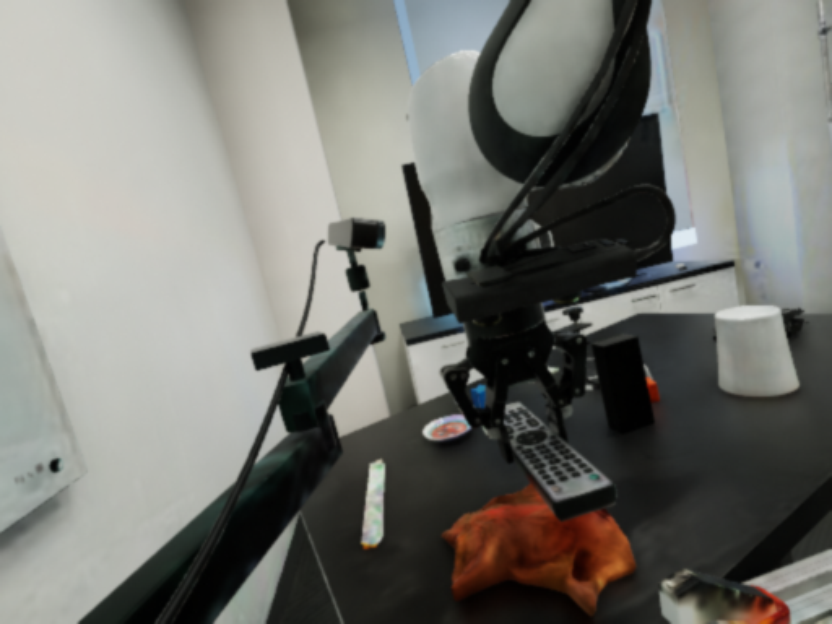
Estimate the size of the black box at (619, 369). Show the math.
Actual size ≈ 13.1 cm
Edges: (613, 336), (632, 430)
Size in the image = √((632 - 613)² + (430 - 336)²) = 96 px
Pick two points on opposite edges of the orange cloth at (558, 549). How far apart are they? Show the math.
Actual size ≈ 17.8 cm
Edges: (442, 537), (633, 557)
Size in the image = √((633 - 442)² + (557 - 537)²) = 192 px
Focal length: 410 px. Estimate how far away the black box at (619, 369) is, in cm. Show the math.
Depth = focal length × actual size / size in the image = 410 × 13.1 / 96 = 55.9 cm
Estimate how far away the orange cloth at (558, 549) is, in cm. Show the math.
Depth = focal length × actual size / size in the image = 410 × 17.8 / 192 = 38.0 cm
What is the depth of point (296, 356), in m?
0.247
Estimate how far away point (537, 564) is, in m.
0.364
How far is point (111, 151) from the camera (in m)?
1.110
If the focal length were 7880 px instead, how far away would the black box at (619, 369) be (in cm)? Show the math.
Depth = focal length × actual size / size in the image = 7880 × 13.1 / 96 = 1075.3 cm
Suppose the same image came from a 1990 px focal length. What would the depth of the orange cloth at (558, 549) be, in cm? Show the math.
Depth = focal length × actual size / size in the image = 1990 × 17.8 / 192 = 184.5 cm
